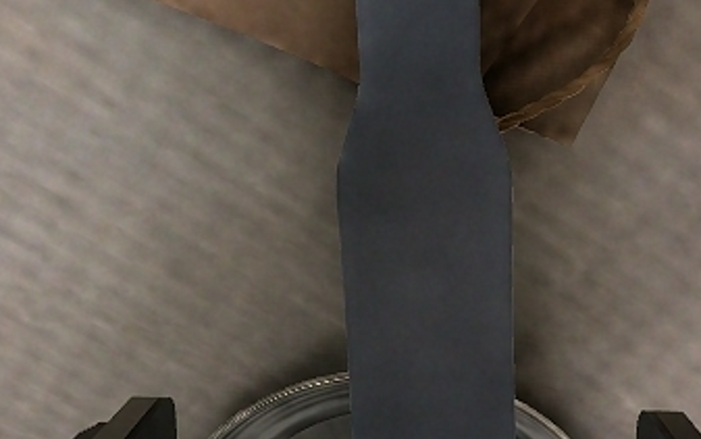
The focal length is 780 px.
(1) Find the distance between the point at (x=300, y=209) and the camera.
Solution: ~205 mm
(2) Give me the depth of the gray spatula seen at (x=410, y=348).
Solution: ~172 mm
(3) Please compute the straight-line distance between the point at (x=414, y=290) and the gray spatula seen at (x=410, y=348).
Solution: ~13 mm
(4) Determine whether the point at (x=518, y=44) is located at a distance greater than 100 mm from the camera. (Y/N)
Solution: Y
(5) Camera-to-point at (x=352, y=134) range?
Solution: ~165 mm
